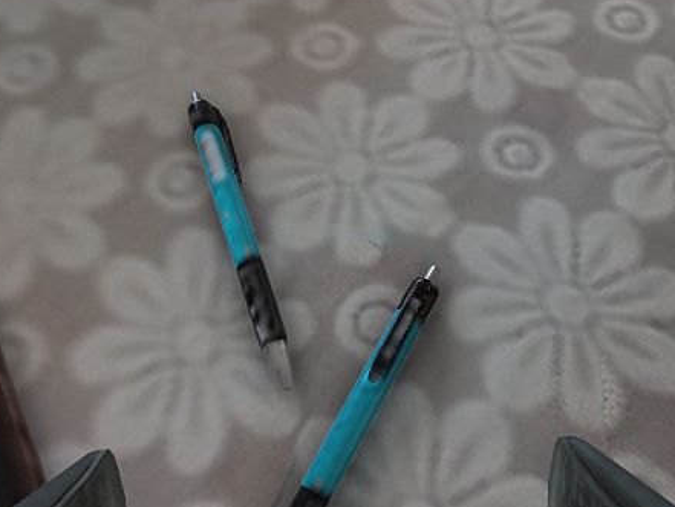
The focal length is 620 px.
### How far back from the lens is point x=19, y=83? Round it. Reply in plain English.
Roughly 0.29m from the viewpoint.

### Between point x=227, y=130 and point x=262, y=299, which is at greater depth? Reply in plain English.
I'd go with point x=227, y=130.

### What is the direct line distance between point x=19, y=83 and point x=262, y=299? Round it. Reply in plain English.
Looks like 0.17m.

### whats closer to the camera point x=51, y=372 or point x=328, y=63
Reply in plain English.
Looks like point x=51, y=372.

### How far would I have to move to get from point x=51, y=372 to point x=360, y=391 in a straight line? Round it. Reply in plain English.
My estimate is 0.11m.

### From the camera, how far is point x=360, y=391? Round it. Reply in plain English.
I'd estimate 0.21m.

